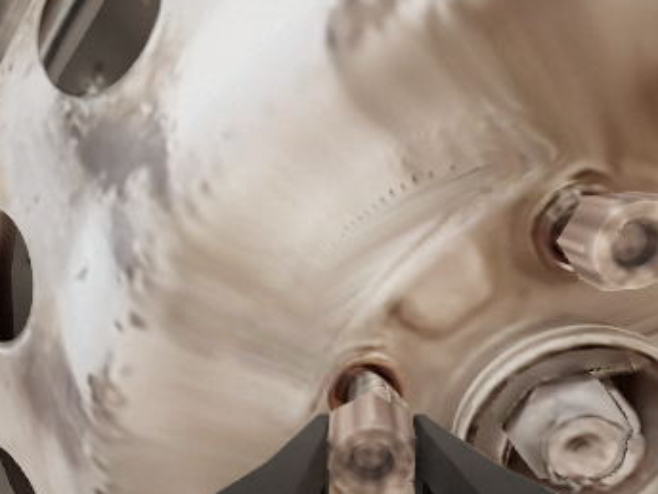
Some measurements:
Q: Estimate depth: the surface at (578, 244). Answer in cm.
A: The depth is 8.1 centimetres.
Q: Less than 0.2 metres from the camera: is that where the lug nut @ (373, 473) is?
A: Yep.
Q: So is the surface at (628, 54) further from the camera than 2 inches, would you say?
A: Yep.
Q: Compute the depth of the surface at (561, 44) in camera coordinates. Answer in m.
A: Looks like 0.070 metres.
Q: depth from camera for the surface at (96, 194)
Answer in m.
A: The surface at (96, 194) sits about 0.079 metres away.
